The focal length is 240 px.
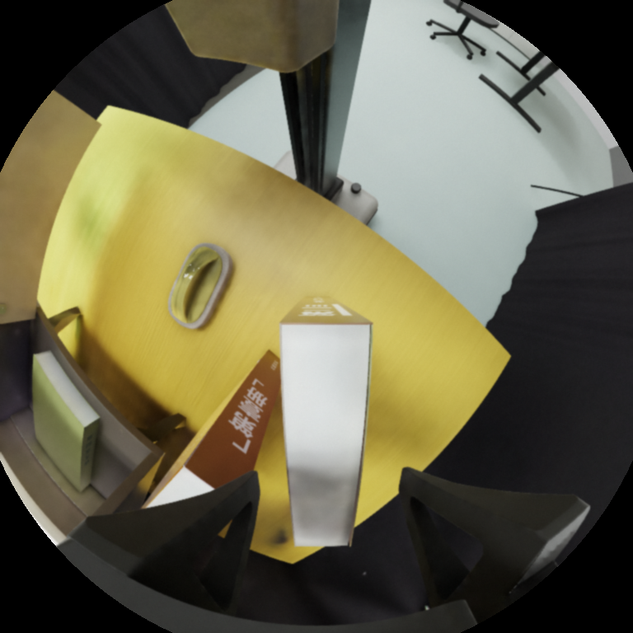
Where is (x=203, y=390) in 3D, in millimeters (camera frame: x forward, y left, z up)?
(372, 197, -128)

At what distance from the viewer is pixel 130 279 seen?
0.35m

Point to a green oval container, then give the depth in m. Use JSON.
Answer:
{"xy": [194, 283], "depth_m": 0.312}

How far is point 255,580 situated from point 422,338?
771 mm

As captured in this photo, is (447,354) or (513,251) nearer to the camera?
(447,354)

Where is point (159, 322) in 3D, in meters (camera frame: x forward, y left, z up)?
(0.359, 0.276, -0.011)

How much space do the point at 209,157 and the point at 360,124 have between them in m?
1.11

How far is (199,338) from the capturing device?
36.2 centimetres

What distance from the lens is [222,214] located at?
1.121 ft

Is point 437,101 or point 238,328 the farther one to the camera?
point 437,101

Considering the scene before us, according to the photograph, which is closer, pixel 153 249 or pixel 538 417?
pixel 153 249

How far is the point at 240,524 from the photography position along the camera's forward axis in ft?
0.21

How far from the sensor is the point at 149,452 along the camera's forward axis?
24.3 cm

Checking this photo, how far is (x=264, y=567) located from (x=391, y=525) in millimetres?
555

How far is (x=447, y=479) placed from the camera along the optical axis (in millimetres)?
696

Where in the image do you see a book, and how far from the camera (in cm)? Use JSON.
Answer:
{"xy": [315, 401], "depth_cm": 9.8}

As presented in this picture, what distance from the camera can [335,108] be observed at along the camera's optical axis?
1.115 ft

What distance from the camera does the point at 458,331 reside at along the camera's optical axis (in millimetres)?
363

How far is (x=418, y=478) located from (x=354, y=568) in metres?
0.91
